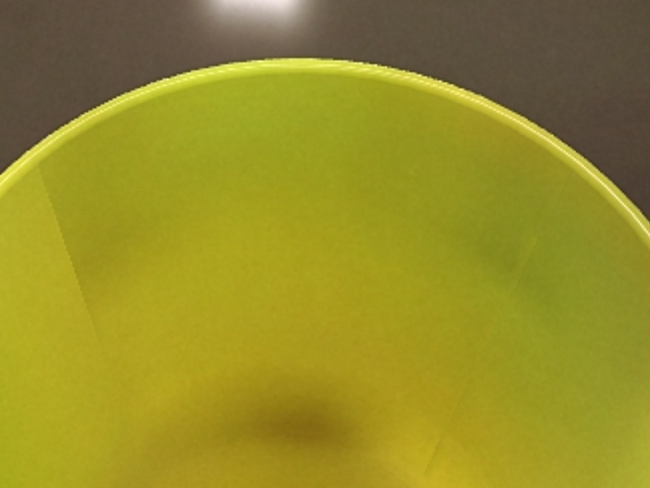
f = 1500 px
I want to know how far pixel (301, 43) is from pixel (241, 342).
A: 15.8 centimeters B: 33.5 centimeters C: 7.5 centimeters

C

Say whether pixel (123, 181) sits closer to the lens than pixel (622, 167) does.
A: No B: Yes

B

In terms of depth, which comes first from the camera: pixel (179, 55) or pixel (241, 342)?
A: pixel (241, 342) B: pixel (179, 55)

A

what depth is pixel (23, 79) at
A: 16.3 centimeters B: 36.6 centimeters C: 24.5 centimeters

C

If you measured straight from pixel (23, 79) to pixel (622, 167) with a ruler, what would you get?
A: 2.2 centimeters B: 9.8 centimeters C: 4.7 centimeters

B

